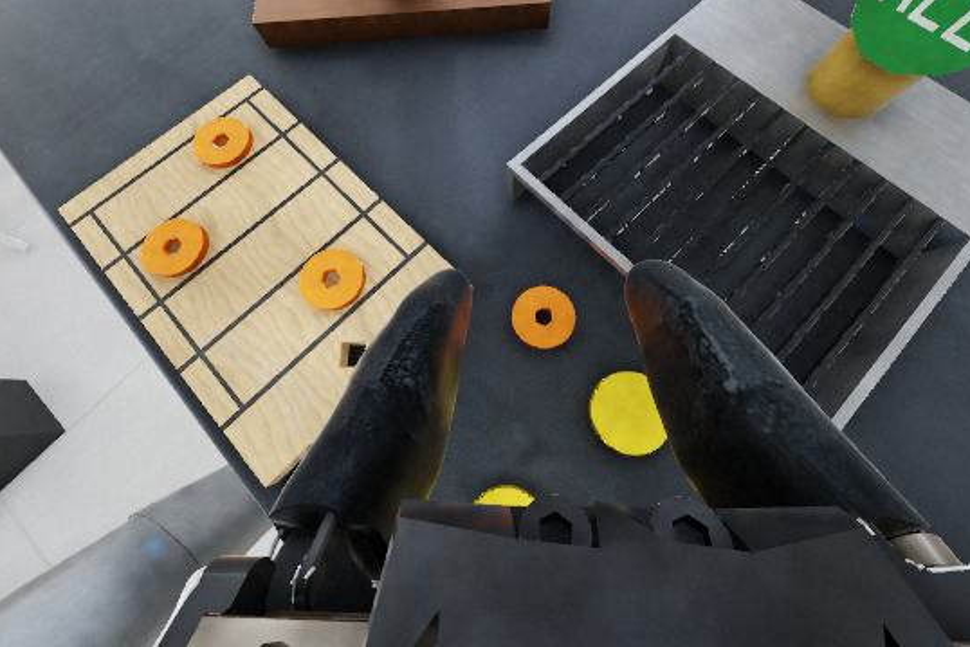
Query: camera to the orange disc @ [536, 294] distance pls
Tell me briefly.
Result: The orange disc @ [536, 294] sits about 0.150 m away.
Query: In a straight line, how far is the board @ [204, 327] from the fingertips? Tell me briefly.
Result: It's 0.139 m.
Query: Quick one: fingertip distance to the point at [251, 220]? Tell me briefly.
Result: 0.136 m from the fingertips.
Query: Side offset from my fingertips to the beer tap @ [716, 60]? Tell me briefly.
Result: About 0.076 m to the right, I think.
